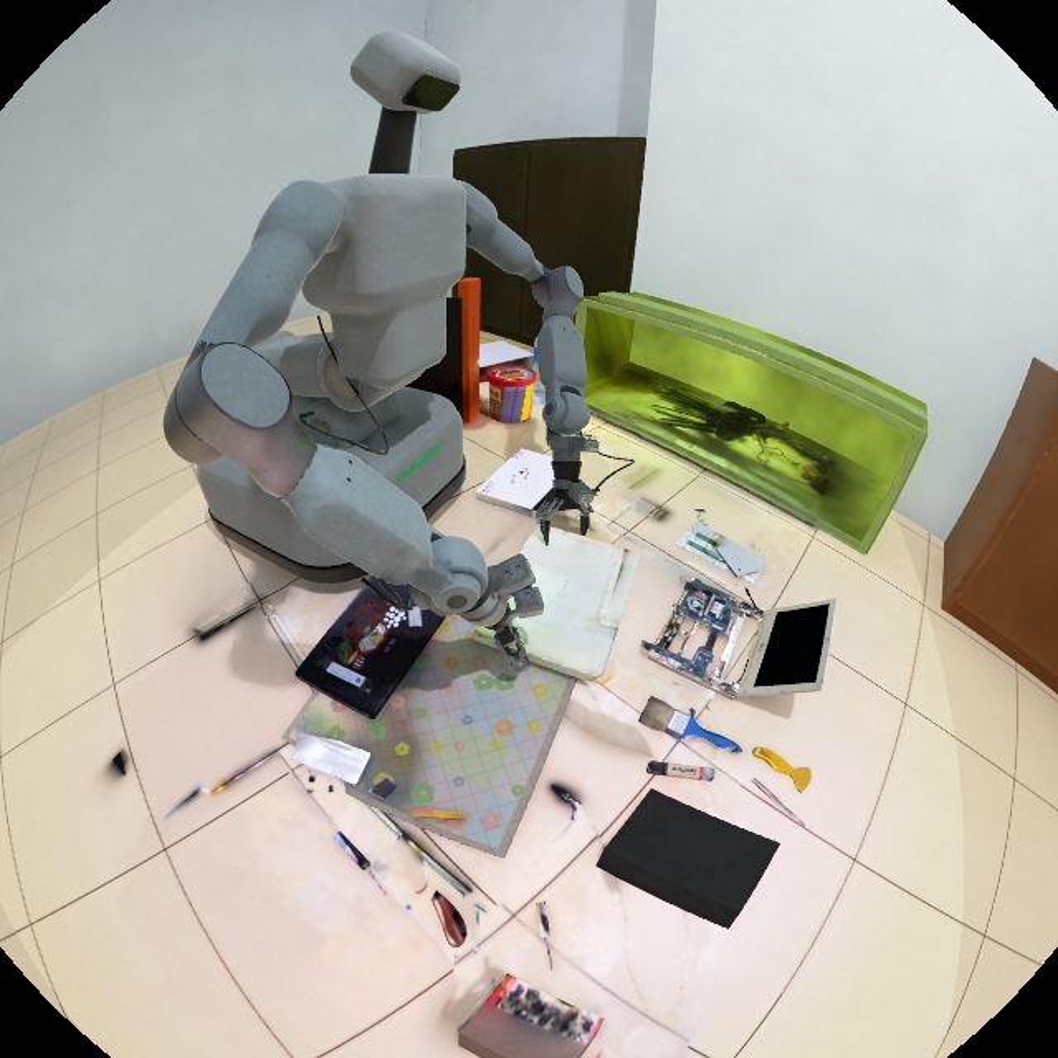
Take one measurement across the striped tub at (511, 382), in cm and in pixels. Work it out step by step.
Physical span ≈ 14.5 cm
Edges: (489, 394), (531, 394)
Span in pixels = 531 - 489 = 42 px
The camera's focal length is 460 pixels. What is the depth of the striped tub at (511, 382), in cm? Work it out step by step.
Depth = focal length · physical span / span in pixels = 460 · 14.5 / 42 = 158.8 cm
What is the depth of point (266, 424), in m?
0.36
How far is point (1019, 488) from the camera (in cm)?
68.8
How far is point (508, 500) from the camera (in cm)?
119.3
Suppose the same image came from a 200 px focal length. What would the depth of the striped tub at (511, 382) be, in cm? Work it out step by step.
Depth = focal length · physical span / span in pixels = 200 · 14.5 / 42 = 69.0 cm
